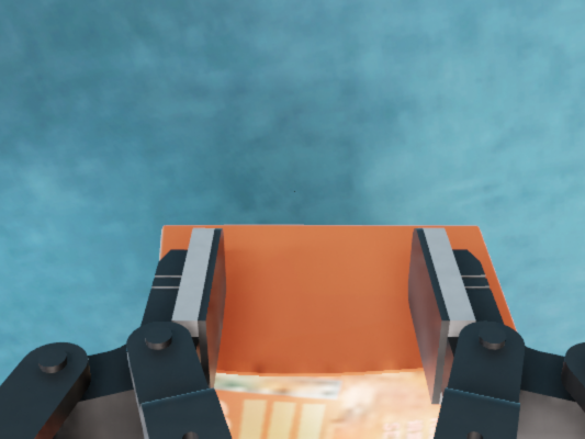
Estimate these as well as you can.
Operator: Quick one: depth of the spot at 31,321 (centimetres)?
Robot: 34.5 cm
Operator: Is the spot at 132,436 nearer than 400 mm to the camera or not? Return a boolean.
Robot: True
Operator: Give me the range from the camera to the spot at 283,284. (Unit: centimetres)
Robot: 20.1 cm
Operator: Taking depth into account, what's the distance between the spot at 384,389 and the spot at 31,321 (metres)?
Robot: 0.208 m
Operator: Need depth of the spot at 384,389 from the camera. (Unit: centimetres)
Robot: 18.4 cm
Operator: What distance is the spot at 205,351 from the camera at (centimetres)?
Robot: 16.0 cm
